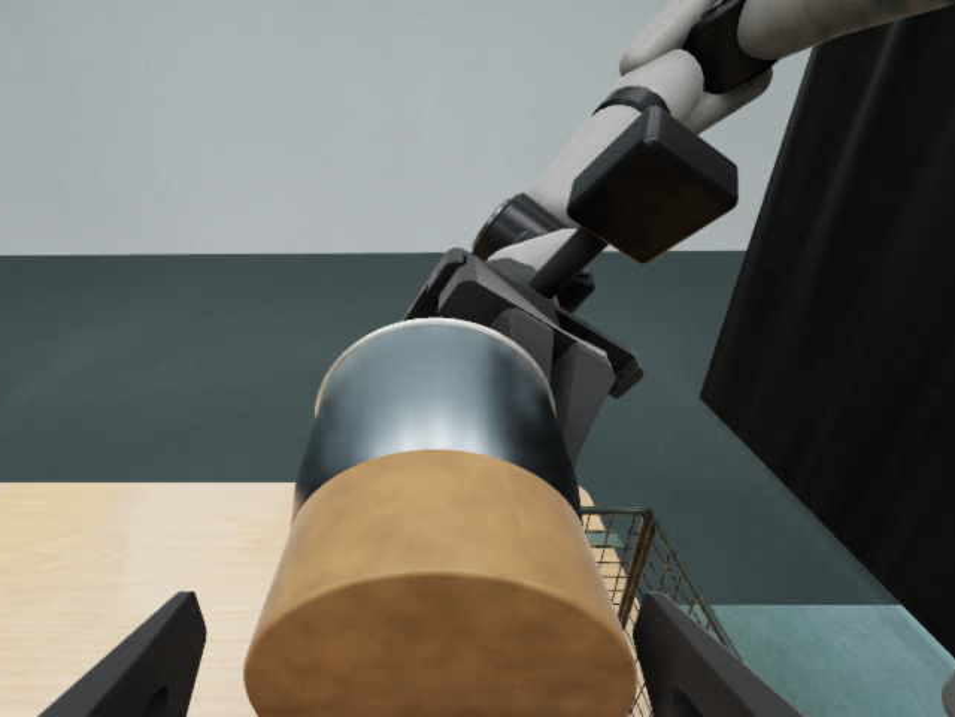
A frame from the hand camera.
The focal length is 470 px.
[INFO] closer to fingertips, the black wire basket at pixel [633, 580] vs the spot at pixel [596, 408]: The spot at pixel [596, 408]
[INFO] TCP advance needed to reach the spot at pixel [667, 153]: 102 millimeters
[INFO] forward gap from the fingertips along the gripper's pointing direction to the spot at pixel [394, 384]: 34 millimeters
[INFO] Up/down (gripper camera) from the gripper axis to the spot at pixel [394, 384]: Up
[INFO] the spot at pixel [667, 153] lateral side relative to the gripper: Right
[INFO] vertical error from the gripper's centerline to the spot at pixel [667, 153], wrist view: 79 millimeters up
